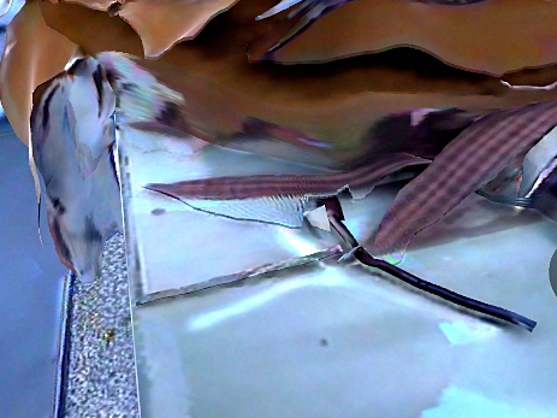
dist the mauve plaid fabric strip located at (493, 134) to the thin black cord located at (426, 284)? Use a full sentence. As the crow flies, the mauve plaid fabric strip located at (493, 134) to the thin black cord located at (426, 284) is 14.3cm.
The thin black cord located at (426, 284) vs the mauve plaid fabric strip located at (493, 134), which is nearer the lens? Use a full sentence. Measured from the camera, the closer of the thin black cord located at (426, 284) and the mauve plaid fabric strip located at (493, 134) is the thin black cord.
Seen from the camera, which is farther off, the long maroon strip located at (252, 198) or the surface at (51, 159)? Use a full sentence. Checking the long maroon strip located at (252, 198) against the surface at (51, 159), the farther from the camera turns out to be the surface at (51, 159).
